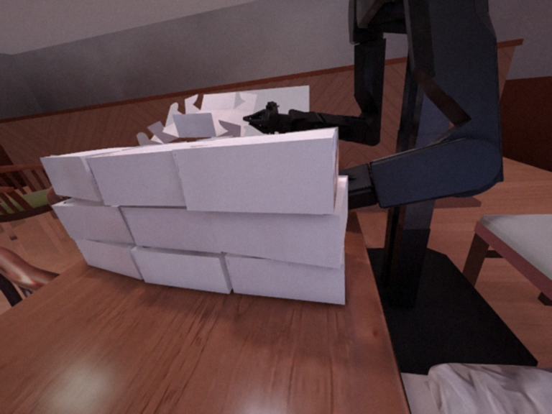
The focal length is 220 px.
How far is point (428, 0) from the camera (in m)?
0.31
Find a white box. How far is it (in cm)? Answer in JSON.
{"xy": [281, 187], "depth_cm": 20.6}
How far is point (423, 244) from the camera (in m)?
0.70
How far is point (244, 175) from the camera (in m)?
0.21
